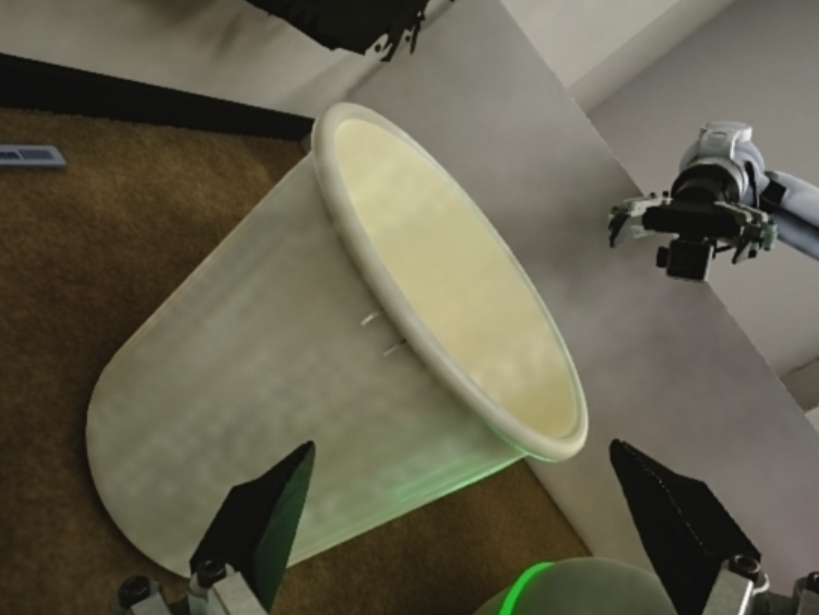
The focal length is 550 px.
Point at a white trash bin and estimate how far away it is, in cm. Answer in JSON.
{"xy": [367, 262], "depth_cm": 23.9}
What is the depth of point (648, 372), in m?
0.837
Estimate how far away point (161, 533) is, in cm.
33.0
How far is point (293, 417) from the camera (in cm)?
27.8
